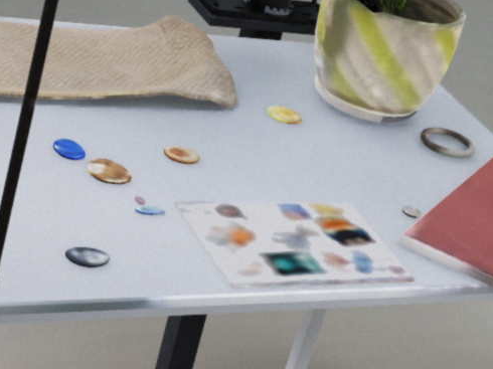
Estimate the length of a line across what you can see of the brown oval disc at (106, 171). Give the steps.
True size ≈ 4.7 cm
Edges: (86, 166), (131, 177)
Apparent size = √((131 - 86)² + (177 - 166)²) = 46 px
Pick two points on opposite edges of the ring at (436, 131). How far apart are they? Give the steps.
True size ≈ 7.4 cm
Edges: (419, 133), (474, 152)
Apparent size = √((474 - 419)² + (152 - 133)²) = 58 px
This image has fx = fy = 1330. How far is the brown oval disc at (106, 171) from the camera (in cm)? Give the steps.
Depth = focal length · true size / apparent size = 1330 · 4.7 / 46 = 135.9 cm
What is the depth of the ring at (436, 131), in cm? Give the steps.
Depth = focal length · true size / apparent size = 1330 · 7.4 / 58 = 169.7 cm
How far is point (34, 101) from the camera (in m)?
0.475
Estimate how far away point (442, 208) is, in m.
1.519
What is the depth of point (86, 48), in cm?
160.1
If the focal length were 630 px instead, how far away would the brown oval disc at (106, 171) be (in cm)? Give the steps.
Depth = focal length · true size / apparent size = 630 · 4.7 / 46 = 64.4 cm
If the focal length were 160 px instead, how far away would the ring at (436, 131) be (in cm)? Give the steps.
Depth = focal length · true size / apparent size = 160 · 7.4 / 58 = 20.4 cm
